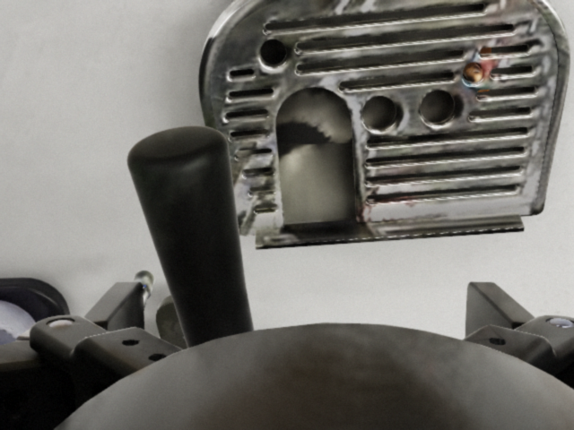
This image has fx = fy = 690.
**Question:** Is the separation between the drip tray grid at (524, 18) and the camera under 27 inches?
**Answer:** Yes.

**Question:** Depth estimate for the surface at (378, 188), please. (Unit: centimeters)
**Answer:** Depth: 37.8 centimeters.

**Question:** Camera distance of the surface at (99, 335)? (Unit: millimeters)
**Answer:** 116 millimeters from the camera.

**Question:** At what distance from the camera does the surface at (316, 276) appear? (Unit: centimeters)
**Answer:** The depth is 45.8 centimeters.

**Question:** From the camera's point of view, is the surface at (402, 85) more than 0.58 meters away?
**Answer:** No.

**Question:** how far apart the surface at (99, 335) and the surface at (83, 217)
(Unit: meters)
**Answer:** The distance is about 0.340 meters.

